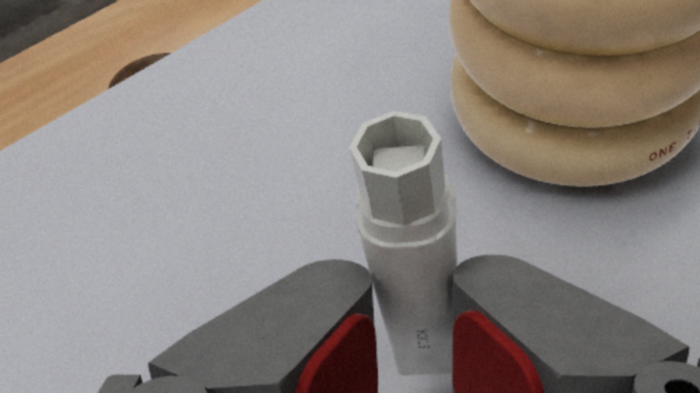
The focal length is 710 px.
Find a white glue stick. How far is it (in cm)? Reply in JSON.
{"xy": [403, 218], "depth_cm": 14.5}
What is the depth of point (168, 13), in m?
0.415
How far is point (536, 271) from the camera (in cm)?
16.2
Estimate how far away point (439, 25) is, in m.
0.354
